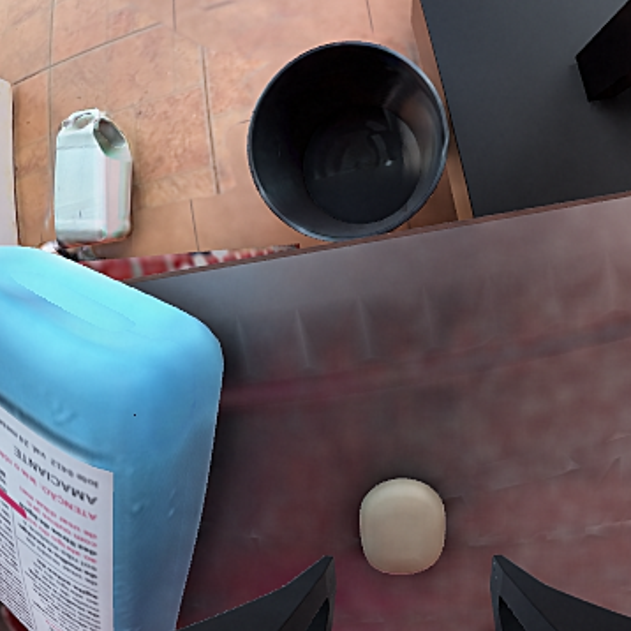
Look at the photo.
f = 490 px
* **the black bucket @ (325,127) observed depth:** 93.4 centimetres.
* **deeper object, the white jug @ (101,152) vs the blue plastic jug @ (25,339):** The white jug.
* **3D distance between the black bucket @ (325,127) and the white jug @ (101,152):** 47.6 centimetres.
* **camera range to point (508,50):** 63.4 centimetres.
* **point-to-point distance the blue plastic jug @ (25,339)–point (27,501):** 4.8 centimetres.
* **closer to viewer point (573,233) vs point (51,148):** Point (573,233).
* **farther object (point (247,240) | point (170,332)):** Point (247,240).
